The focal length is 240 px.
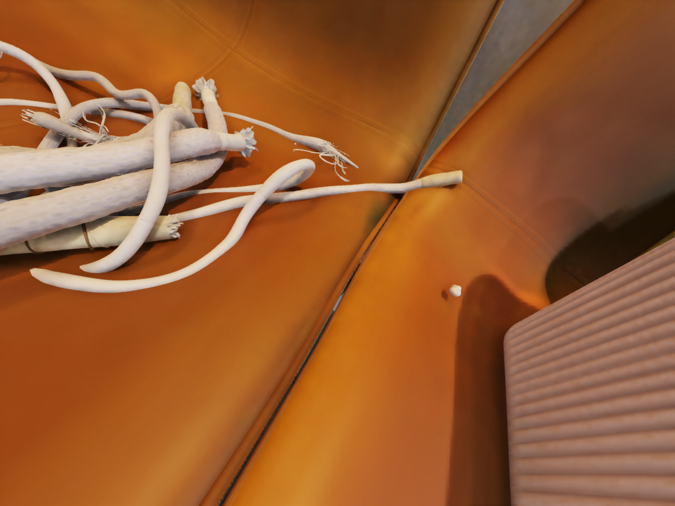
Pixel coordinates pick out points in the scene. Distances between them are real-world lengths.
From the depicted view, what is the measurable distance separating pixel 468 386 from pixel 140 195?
0.190 m

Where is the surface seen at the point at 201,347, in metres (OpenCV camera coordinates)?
(-0.050, 0.035, 0.090)

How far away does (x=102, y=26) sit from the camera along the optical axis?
22.0 centimetres

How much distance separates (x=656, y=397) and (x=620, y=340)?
0.025 metres

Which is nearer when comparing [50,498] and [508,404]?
[50,498]

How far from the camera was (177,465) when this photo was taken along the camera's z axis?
0.069 metres

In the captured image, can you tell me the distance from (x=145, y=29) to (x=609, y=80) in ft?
1.208

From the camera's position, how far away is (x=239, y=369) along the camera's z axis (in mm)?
89

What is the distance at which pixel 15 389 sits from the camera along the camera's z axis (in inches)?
2.86

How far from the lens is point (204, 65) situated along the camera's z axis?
22.9 centimetres

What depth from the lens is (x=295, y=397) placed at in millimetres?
90

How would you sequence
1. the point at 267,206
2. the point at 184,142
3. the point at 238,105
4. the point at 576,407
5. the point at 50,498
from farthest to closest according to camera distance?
the point at 238,105, the point at 267,206, the point at 184,142, the point at 576,407, the point at 50,498

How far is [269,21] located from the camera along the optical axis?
0.729 ft

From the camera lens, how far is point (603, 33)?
0.437 feet

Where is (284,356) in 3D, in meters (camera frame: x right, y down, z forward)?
(-0.022, 0.043, 0.101)

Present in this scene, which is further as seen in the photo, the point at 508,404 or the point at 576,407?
the point at 508,404

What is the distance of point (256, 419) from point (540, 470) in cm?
12.1

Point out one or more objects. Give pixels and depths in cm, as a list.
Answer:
- short white cord [46, 118]: 13.4 cm
- white rope [44, 172]: 9.5 cm
